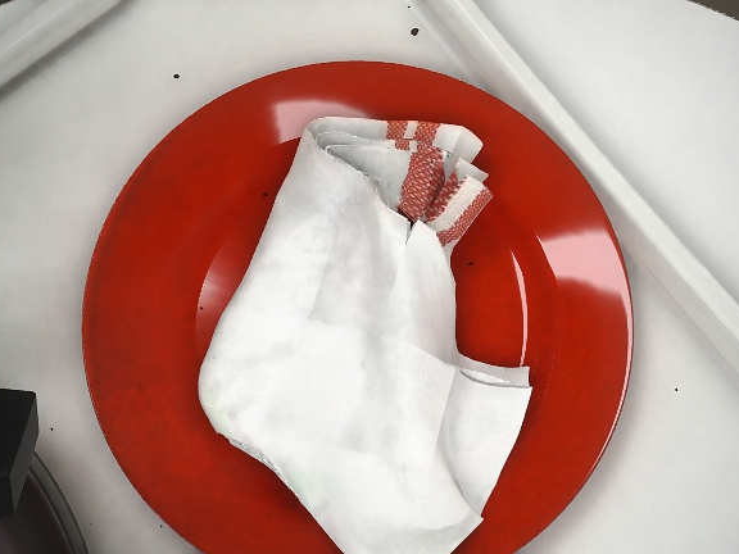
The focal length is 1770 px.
distance camera the white cloth located at column 314, row 331 Answer: approx. 821 mm
Tell me the distance between point column 608, row 154 and the white cloth located at column 314, row 331. Answer: approx. 176 mm
Guess how far point column 162, row 166 is from the lens. Answer: approx. 844 mm
